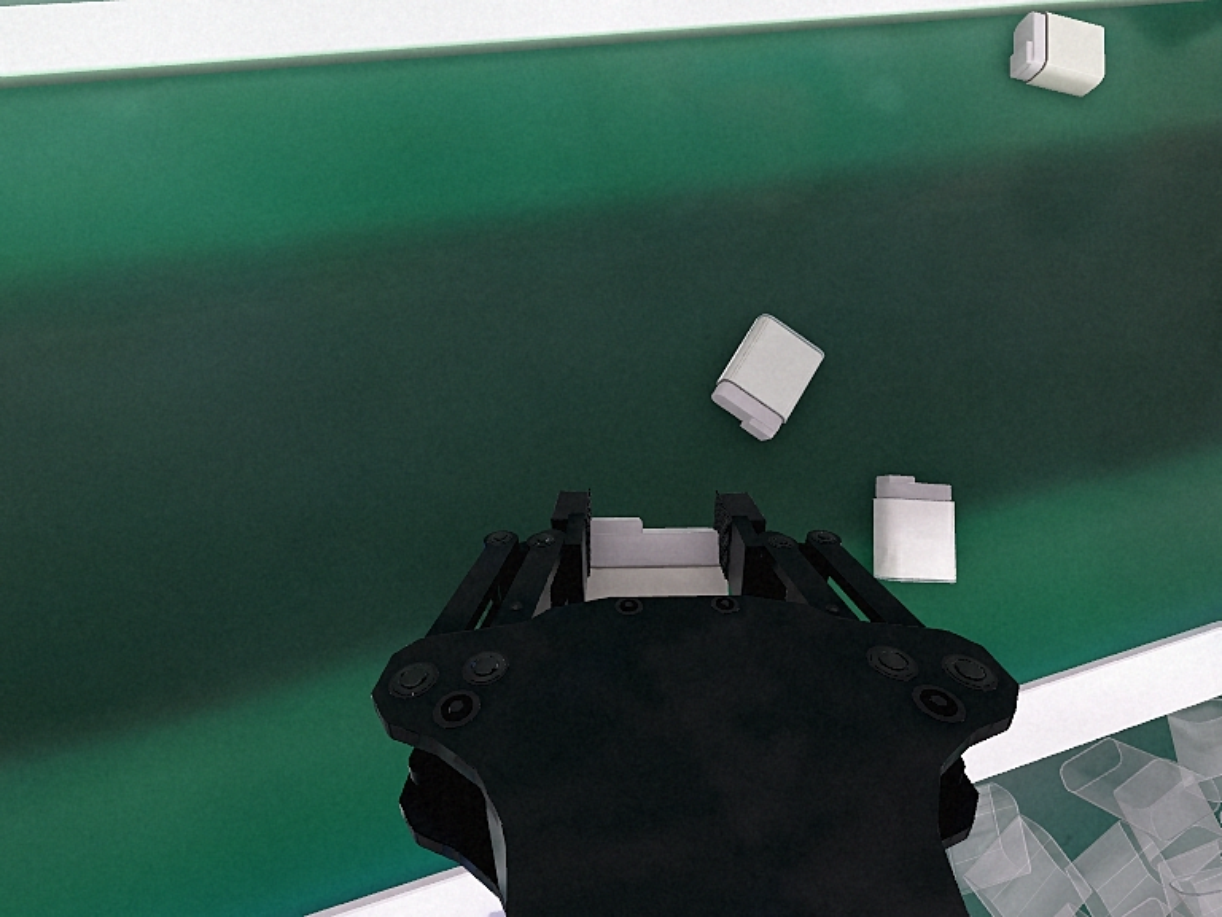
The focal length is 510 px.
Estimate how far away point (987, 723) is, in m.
0.064
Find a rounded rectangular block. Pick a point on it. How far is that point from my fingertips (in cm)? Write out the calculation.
Where the fingertips would meet: pixel (652, 513), depth ≈ 14.3 cm
Rounded rectangular block: pixel (777, 384), depth ≈ 26.2 cm
Ahead = object depth - fingertip depth = 26.2 - 14.3 = 11.9 cm
Right of the fingertips ≈ 7.4 cm
Down from the fingertips ≈ -5.4 cm
Distance = √(ahead² + right² + down²) = √(11.9² + 7.4² + (-5.4)²) = 15.0 cm
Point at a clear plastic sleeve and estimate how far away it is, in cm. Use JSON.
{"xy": [1146, 796], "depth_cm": 24.6}
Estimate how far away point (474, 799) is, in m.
0.078
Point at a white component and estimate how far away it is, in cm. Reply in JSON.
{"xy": [1074, 53], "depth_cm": 31.4}
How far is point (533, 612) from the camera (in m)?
0.090
